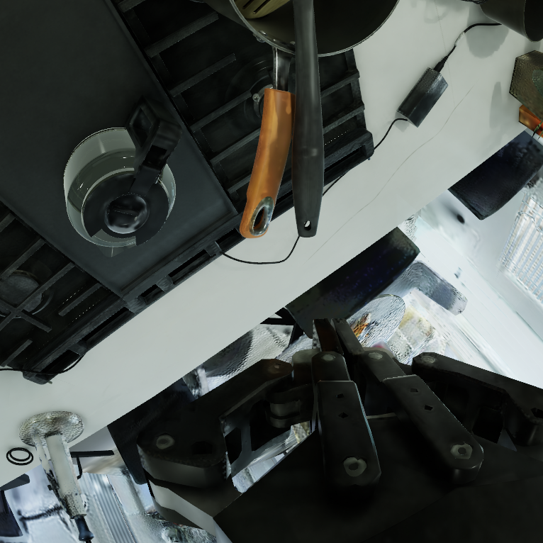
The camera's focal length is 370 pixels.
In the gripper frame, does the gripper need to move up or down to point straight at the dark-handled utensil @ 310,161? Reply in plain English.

In the gripper's own frame, the vertical direction toward the dark-handled utensil @ 310,161 is up.

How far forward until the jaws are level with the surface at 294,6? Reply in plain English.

The along-axis distance from the fingertips to the surface at 294,6 works out to 145 millimetres.

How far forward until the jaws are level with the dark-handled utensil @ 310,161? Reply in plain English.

The along-axis distance from the fingertips to the dark-handled utensil @ 310,161 works out to 163 millimetres.

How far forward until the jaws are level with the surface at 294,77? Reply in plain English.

The along-axis distance from the fingertips to the surface at 294,77 works out to 383 millimetres.

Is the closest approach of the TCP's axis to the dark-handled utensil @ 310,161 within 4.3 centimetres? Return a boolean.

False

